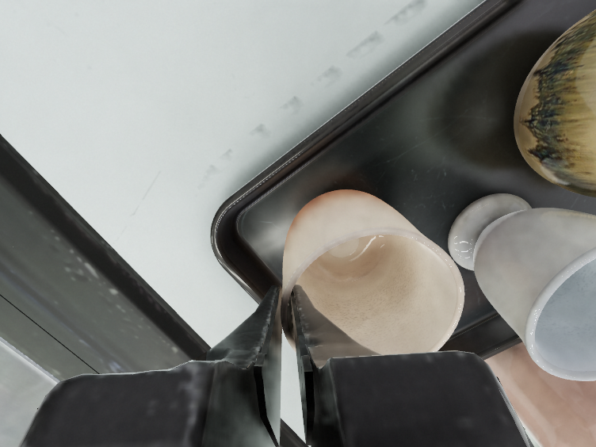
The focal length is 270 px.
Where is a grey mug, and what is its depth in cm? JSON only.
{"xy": [592, 308], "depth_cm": 16.7}
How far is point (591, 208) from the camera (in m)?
0.213
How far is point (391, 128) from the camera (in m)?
0.187
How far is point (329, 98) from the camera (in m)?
0.181
